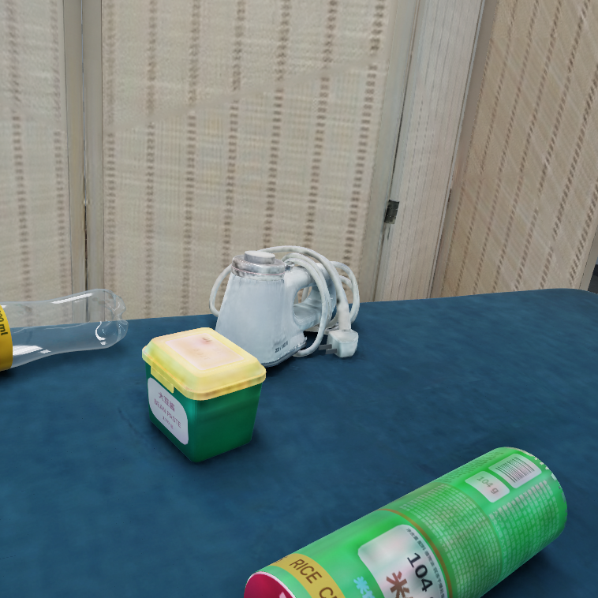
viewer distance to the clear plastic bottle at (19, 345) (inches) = 19.5
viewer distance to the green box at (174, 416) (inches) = 16.6
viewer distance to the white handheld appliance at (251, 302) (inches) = 21.2
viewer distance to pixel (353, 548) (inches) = 10.6
